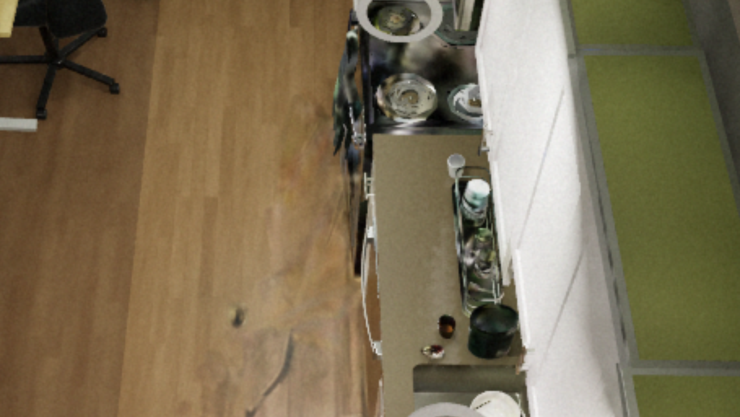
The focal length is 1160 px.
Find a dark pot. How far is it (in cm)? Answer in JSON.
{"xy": [498, 329], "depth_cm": 381.1}
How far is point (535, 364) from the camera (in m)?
2.935
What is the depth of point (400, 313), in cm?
388.5
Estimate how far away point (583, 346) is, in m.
2.499
